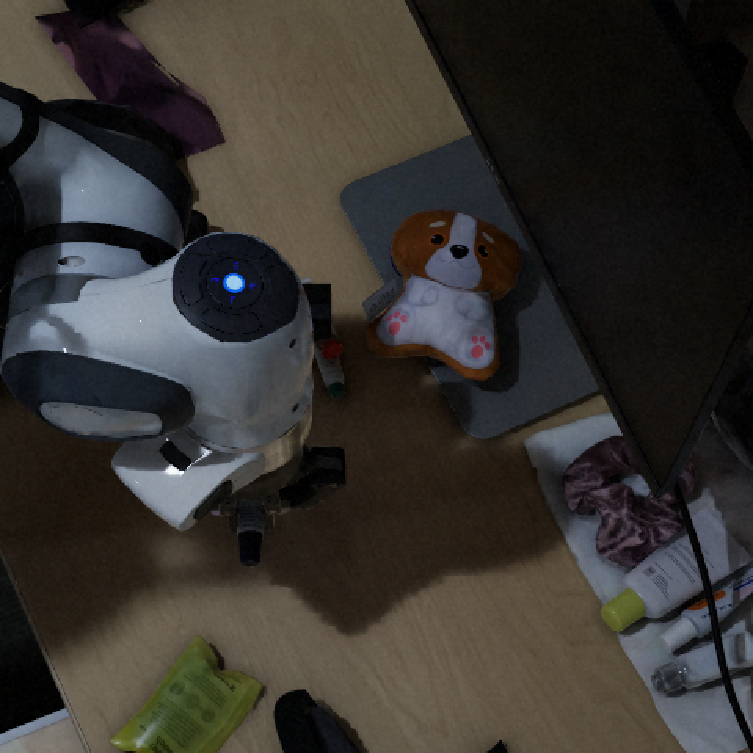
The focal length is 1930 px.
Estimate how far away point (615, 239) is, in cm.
120.5
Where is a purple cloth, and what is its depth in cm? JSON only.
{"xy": [190, 124], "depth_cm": 157.8}
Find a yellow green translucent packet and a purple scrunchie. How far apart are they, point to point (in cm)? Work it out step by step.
Yellow green translucent packet: at (192, 687), depth ≈ 135.8 cm
Purple scrunchie: at (639, 537), depth ≈ 143.2 cm
Offset across the image ≈ 33.6 cm
Depth offset = 143.2 − 135.8 = 7.4 cm
Straight-line distance = √(offset across the image² + depth offset²) = √(33.6² + 7.4²) = 34.4 cm
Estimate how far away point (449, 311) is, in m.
1.445
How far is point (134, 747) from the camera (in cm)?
134.2
